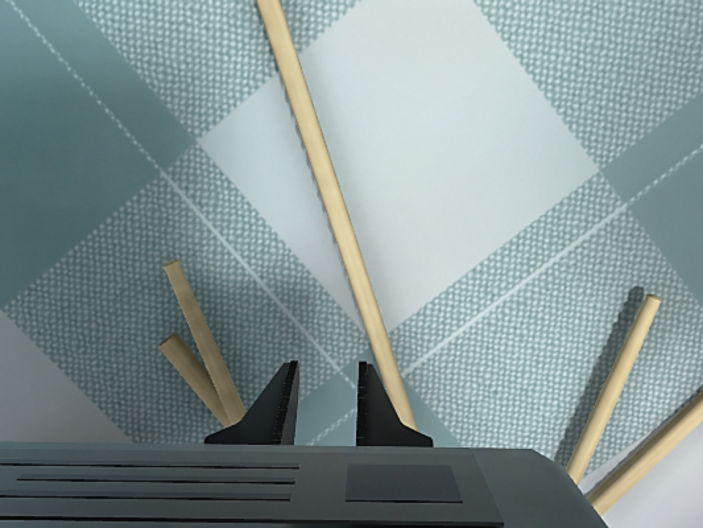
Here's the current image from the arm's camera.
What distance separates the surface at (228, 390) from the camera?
22.3 centimeters
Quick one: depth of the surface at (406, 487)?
4.3 centimeters
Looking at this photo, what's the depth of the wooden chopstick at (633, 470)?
23.3 centimeters
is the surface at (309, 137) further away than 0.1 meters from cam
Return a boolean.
True
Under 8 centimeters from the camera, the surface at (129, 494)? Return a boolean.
True
